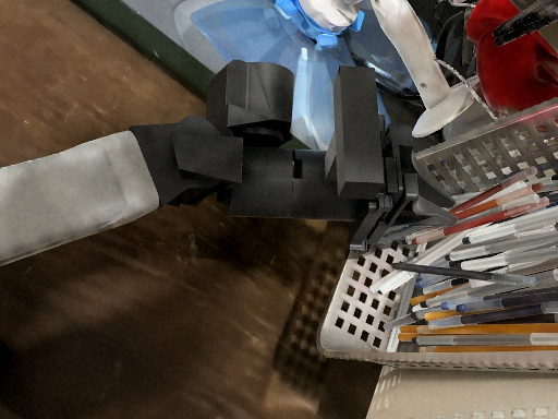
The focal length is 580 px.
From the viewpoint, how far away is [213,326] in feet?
1.945

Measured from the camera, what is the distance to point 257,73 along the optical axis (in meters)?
0.462

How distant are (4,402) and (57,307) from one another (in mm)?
87

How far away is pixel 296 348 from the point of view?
64.1 centimetres

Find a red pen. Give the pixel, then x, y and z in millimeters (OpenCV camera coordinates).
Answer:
(486, 206), at (179, -2, 498)

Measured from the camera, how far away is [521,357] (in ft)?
1.112

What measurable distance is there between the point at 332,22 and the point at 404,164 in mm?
210

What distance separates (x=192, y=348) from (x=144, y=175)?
25.4 cm

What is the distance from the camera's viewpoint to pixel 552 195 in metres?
0.469

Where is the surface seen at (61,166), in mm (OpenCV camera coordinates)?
(-136, -27, 361)

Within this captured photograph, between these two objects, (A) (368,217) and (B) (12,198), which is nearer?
(B) (12,198)

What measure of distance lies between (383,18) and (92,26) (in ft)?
0.952

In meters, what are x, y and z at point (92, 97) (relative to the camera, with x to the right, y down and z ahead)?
(-0.184, -0.110, 0.566)

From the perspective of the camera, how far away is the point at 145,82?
59.9 centimetres

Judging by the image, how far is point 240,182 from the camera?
1.353ft

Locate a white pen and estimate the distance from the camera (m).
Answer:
(510, 244), 0.470 m

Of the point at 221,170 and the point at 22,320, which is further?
the point at 22,320

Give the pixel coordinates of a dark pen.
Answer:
(548, 306)

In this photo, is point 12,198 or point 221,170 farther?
point 221,170

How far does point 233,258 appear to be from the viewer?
619mm
